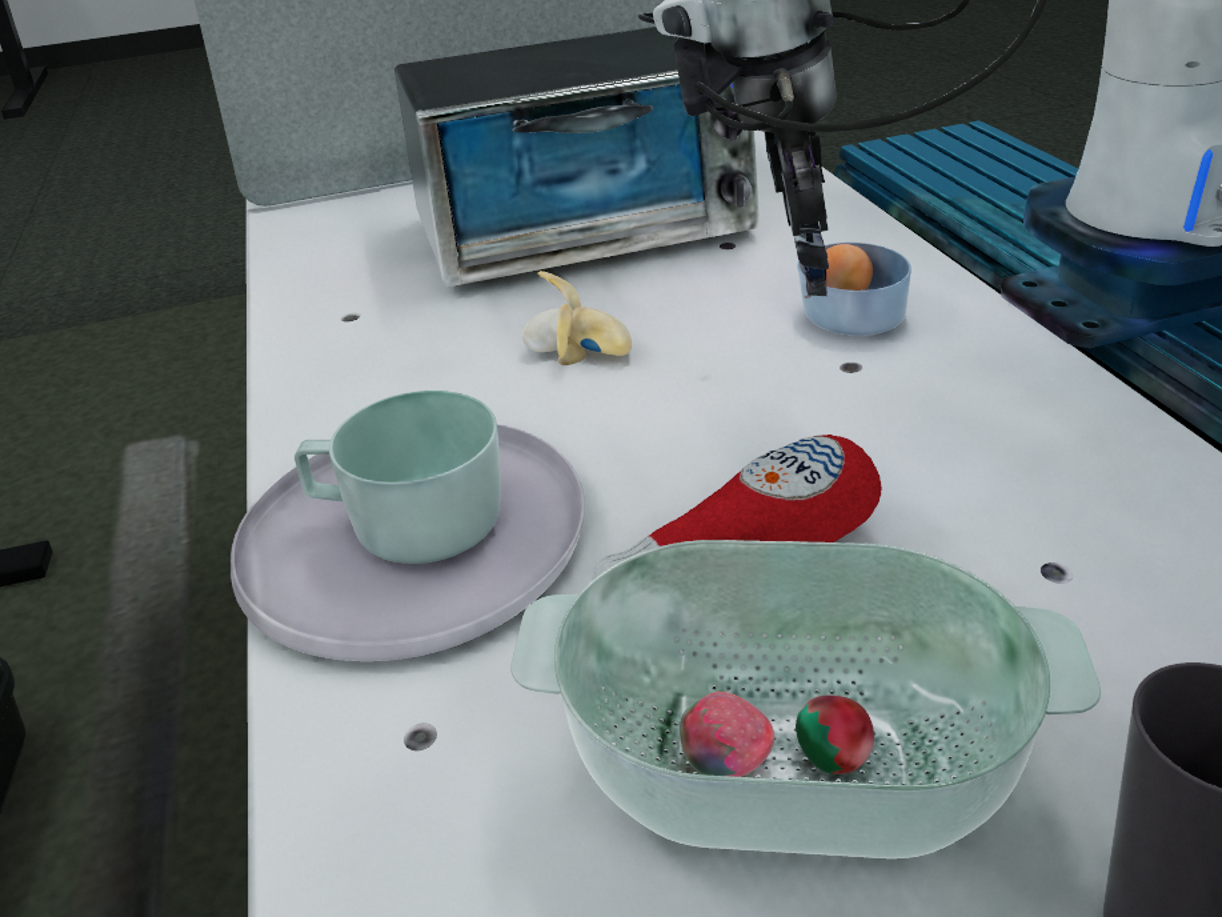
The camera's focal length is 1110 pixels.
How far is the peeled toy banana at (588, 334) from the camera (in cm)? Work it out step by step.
Actual size ≈ 9.7 cm
Endpoints: (542, 311), (626, 353)
Size in pixels = sqrt((626 - 542)^2 + (353 - 311)^2) = 94 px
Distance from the camera = focal length * actual size / size in pixels = 1110 * 9.7 / 94 = 114.5 cm
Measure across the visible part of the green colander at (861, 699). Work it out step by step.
Actual size ≈ 29.0 cm
Endpoints: (514, 678), (1074, 713)
Size in pixels = sqrt((1074 - 514)^2 + (713 - 678)^2) = 561 px
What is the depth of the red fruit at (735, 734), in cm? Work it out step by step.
Actual size ≈ 5.4 cm
Endpoints: (679, 734), (773, 734)
Size in pixels = 773 - 679 = 94 px
Distance from the camera = focal length * actual size / size in pixels = 1110 * 5.4 / 94 = 63.8 cm
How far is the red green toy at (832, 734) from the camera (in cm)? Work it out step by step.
Actual size ≈ 4.4 cm
Endpoints: (797, 734), (874, 734)
Size in pixels = 874 - 797 = 77 px
Distance from the camera = focal length * actual size / size in pixels = 1110 * 4.4 / 77 = 63.4 cm
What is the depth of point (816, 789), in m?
0.534
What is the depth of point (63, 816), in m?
1.357
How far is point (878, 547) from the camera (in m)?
0.677
